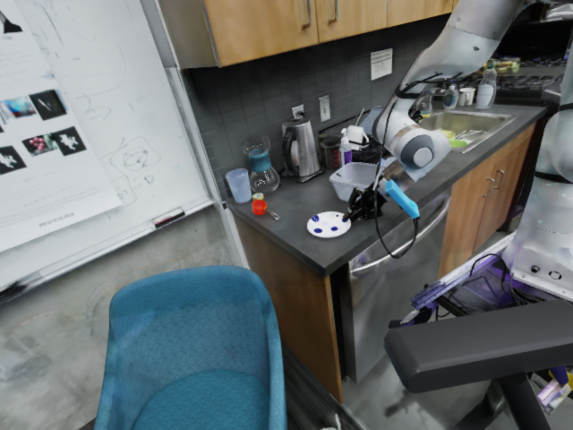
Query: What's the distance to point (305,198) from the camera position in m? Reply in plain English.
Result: Roughly 1.112 m.
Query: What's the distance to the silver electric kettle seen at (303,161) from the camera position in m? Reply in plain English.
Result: Roughly 1.198 m.
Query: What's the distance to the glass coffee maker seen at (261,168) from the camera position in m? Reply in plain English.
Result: Roughly 1.142 m.
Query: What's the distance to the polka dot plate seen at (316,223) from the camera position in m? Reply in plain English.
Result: Roughly 0.945 m.
